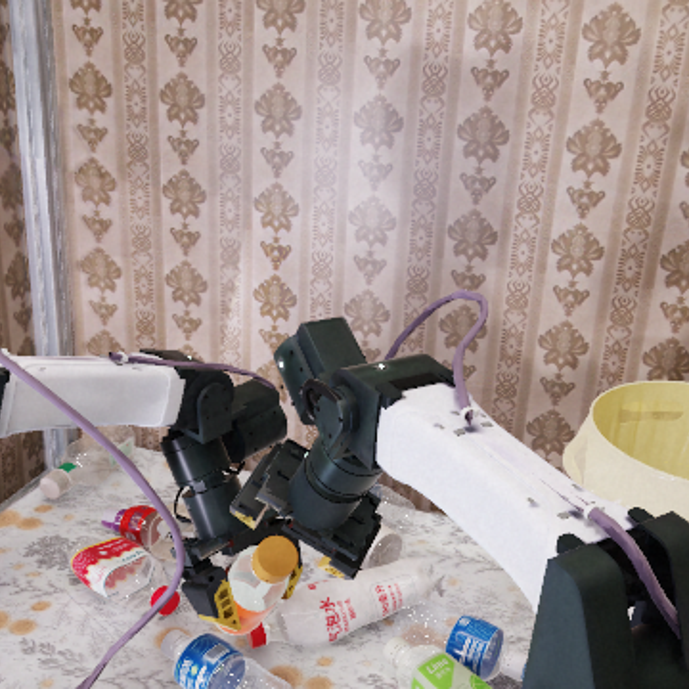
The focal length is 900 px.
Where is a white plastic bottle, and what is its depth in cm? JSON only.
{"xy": [379, 596], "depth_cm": 109.3}
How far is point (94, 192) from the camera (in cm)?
133.3
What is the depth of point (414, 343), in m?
1.286
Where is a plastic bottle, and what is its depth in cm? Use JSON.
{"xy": [136, 584], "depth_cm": 107.1}
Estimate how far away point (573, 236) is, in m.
1.174
